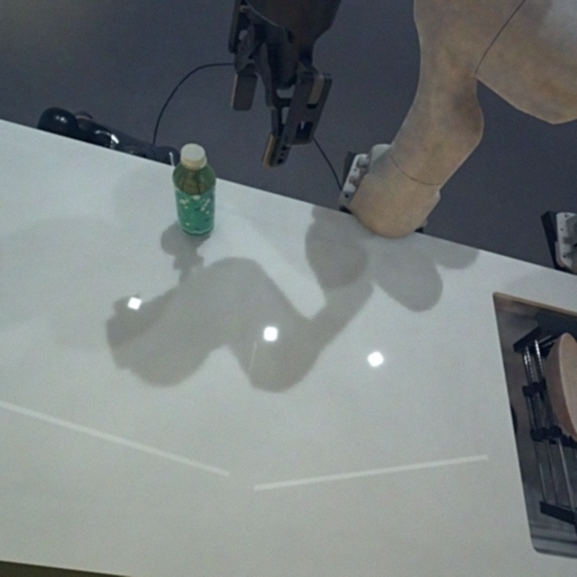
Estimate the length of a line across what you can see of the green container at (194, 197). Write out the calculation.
Physical size ~ 5.6 cm
Edge pixels: (175, 199), (215, 199)
Apparent size = 215 - 175 = 40 px
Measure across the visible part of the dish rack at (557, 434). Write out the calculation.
Physical size ~ 35.6 cm
Edge pixels: (545, 313), (545, 514)
Apparent size = 514 - 313 = 201 px
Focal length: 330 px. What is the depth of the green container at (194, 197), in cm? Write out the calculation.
Distance = focal length * physical size / apparent size = 330 * 5.6 / 40 = 46.2 cm
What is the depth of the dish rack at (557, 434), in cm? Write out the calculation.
Distance = focal length * physical size / apparent size = 330 * 35.6 / 201 = 58.4 cm
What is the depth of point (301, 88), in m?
0.248
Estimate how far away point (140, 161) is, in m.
0.589
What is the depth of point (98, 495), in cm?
37.3
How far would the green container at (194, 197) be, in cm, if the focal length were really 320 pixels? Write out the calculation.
Distance = focal length * physical size / apparent size = 320 * 5.6 / 40 = 44.8 cm
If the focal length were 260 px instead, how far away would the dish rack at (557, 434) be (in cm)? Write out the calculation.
Distance = focal length * physical size / apparent size = 260 * 35.6 / 201 = 46.0 cm
